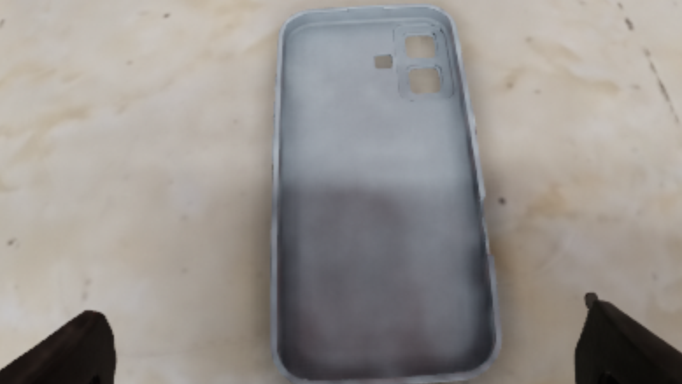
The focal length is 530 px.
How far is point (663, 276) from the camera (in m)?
0.176
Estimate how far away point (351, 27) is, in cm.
22.6
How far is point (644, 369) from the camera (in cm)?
7.5
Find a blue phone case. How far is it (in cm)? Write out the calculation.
Pixel: (349, 162)
Endpoints: (271, 199), (485, 192)
Size in the image = √((485 − 271)² + (199 − 192)²) = 214 px
Real size ≈ 7.4 cm
Distance from the camera = focal length × real size / size in the image = 530 × 7.4 / 214 = 18.3 cm
